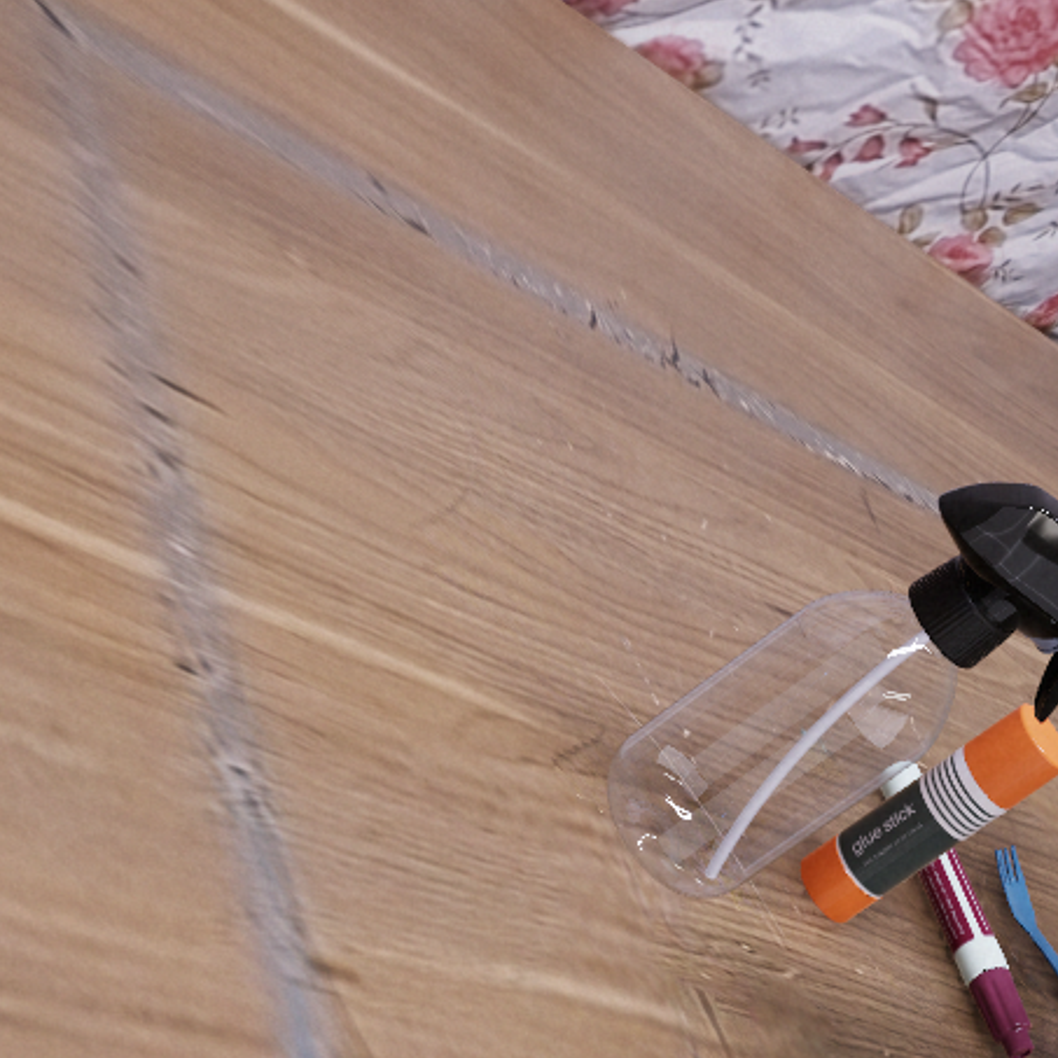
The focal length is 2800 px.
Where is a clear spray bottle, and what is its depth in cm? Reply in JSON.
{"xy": [755, 743], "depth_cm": 87.5}
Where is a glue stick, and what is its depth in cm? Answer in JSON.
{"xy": [862, 848], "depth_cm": 98.3}
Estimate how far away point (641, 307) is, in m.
1.224
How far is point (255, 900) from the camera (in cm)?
72.7
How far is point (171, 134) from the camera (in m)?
0.966
